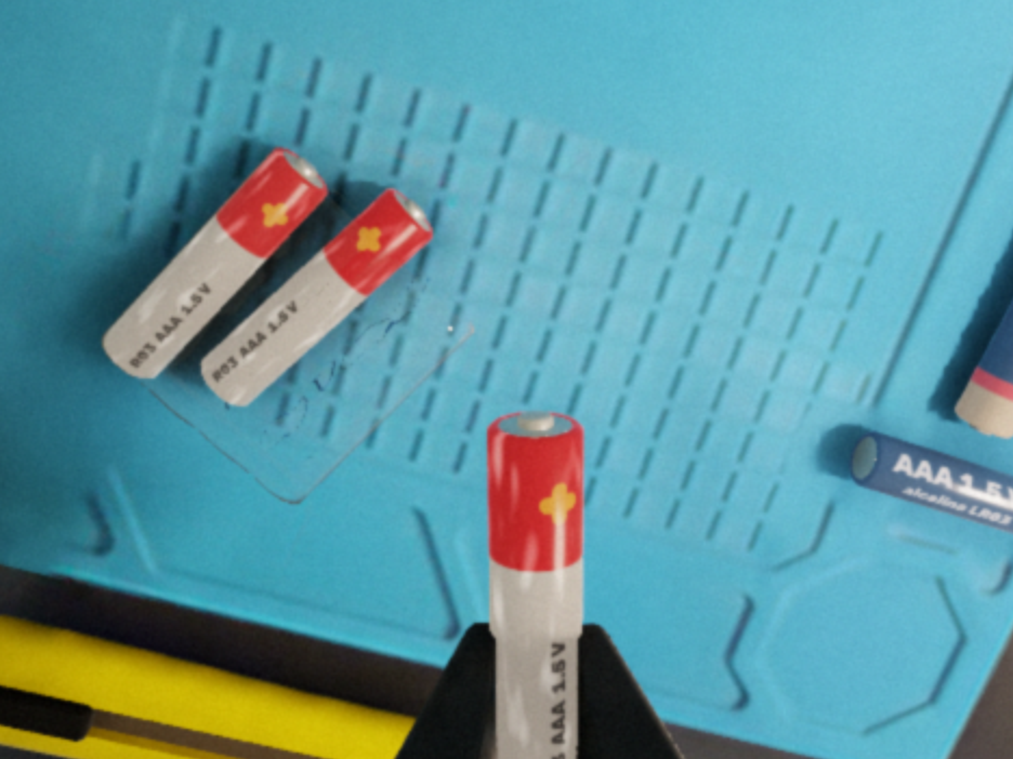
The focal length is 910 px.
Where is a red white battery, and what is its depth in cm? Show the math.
Pixel: (529, 558)
Opposite edges: (489, 609), (582, 609)
Apparent size = 582 - 489 = 93 px
Real size ≈ 1.0 cm
Distance from the camera = focal length × real size / apparent size = 910 × 1.0 / 93 = 9.8 cm
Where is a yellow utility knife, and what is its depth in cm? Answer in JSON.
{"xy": [273, 738], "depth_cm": 16.5}
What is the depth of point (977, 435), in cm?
16.3
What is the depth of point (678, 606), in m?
0.170
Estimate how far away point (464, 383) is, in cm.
15.8
